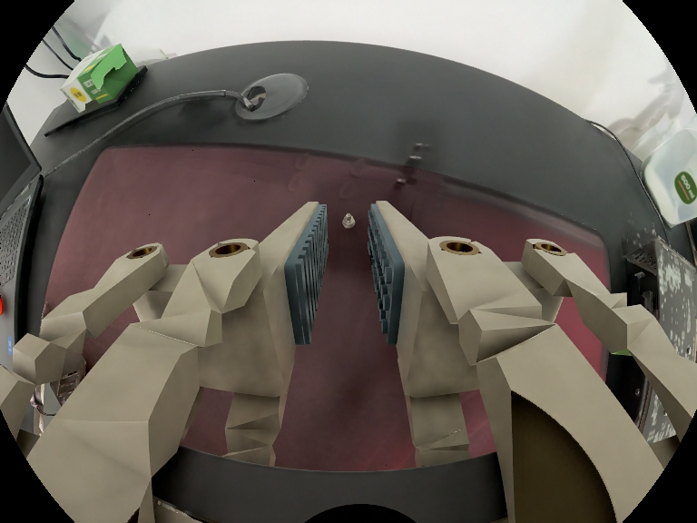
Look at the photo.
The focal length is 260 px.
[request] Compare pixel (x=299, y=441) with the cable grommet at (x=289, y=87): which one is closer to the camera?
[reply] Pixel (x=299, y=441).
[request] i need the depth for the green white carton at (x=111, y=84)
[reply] Roughly 163 millimeters.
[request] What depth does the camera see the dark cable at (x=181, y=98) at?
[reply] Roughly 151 millimeters.
